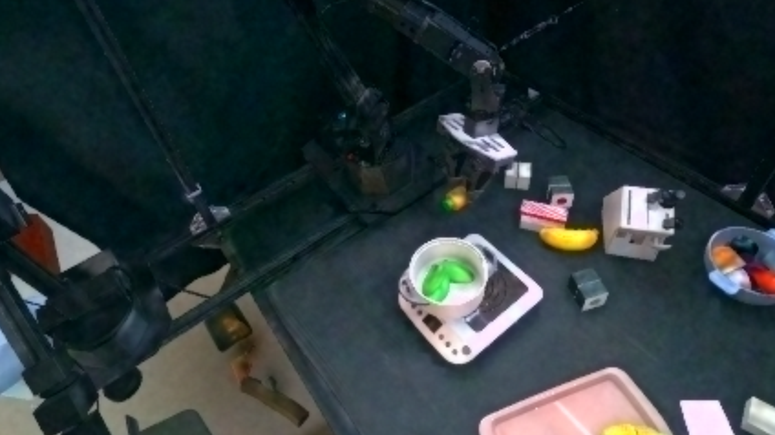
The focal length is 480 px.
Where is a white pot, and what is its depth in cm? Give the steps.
Pixel: (421, 260)
Opposite edges: (429, 313), (465, 241)
Apparent span = sqrt((465 - 429)^2 + (313 - 241)^2) = 80 px
Physical span ≈ 12.1 cm
Depth = focal length * physical span / apparent span = 480 * 12.1 / 80 = 72.6 cm
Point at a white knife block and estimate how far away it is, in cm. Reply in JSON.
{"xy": [640, 227], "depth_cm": 69.9}
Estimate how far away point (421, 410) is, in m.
0.648
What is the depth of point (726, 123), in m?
0.790
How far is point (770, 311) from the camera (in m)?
0.695
